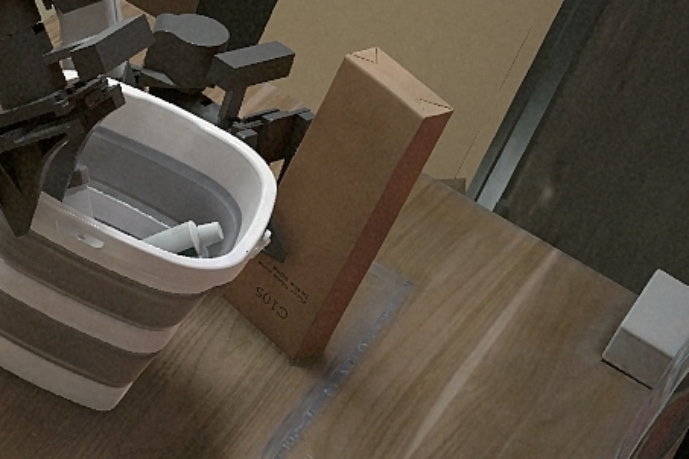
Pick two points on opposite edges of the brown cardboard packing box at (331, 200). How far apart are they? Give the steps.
Actual size ≈ 10.7 cm
Edge pixels: (284, 176), (389, 231)
Size in pixels = √((389 − 284)² + (231 − 176)²) = 119 px
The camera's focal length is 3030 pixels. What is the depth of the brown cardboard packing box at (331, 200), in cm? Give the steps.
Depth = focal length × actual size ÷ size in pixels = 3030 × 10.7 ÷ 119 = 272.4 cm
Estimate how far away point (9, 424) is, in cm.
255.0
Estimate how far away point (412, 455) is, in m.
2.72
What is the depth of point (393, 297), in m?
2.92
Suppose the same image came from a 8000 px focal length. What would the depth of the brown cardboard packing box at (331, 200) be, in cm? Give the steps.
Depth = focal length × actual size ÷ size in pixels = 8000 × 10.7 ÷ 119 = 719.3 cm
